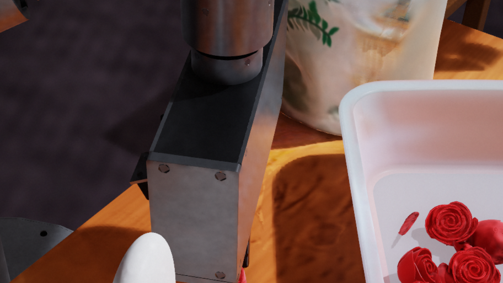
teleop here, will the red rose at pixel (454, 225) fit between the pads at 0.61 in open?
No.
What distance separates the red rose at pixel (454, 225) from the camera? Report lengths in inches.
23.3 in.
